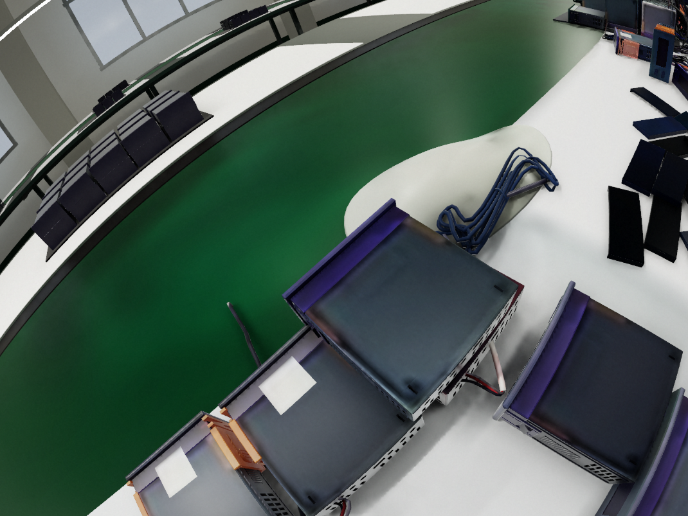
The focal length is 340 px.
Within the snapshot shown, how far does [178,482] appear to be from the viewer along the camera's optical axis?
0.14m

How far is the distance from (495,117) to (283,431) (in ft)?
1.14

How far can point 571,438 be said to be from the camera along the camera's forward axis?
0.11 metres

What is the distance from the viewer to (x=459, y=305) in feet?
0.44

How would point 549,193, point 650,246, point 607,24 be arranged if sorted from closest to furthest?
point 650,246 < point 549,193 < point 607,24

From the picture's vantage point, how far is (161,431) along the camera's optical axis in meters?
0.20

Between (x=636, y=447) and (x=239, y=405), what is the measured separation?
0.20m

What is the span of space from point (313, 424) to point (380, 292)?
0.07 metres

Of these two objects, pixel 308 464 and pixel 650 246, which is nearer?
pixel 308 464

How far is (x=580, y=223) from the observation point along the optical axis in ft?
0.66

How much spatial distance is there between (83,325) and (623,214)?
541mm

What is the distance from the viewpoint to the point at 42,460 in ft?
0.66

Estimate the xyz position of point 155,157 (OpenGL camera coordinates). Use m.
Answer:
(-0.355, 0.189, -0.544)

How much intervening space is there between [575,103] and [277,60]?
2.272ft

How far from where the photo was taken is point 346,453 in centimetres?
13.6

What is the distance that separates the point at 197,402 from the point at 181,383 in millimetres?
25

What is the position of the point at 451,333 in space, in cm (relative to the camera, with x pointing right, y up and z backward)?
(4.4, -3.1, -12.9)

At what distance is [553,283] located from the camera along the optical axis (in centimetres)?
18.3

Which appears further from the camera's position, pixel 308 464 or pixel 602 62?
pixel 602 62

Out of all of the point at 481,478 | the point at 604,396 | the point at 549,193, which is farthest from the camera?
the point at 549,193

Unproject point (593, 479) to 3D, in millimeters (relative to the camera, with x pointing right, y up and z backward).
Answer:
(124, -111, -108)

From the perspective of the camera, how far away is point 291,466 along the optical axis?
137 mm

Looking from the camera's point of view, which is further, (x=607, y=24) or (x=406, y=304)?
(x=607, y=24)
